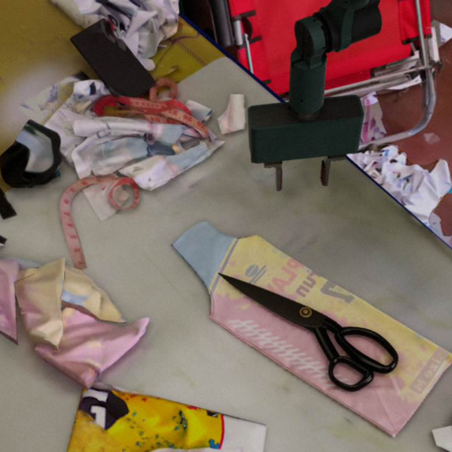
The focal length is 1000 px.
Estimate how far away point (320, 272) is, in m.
1.456
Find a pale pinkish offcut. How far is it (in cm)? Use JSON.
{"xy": [235, 120], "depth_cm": 163.2}
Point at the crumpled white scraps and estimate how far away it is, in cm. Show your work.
Position in the image: (91, 94)
Opposite edges: (88, 110), (93, 79)
Span in pixels = √((93 - 88)² + (110 - 79)²) = 31 px
Physical span ≈ 5.1 cm
Distance from the camera = focal length × physical span / span in pixels = 1000 × 5.1 / 31 = 164.5 cm
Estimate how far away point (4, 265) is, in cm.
151.0
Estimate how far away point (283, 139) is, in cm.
137.4
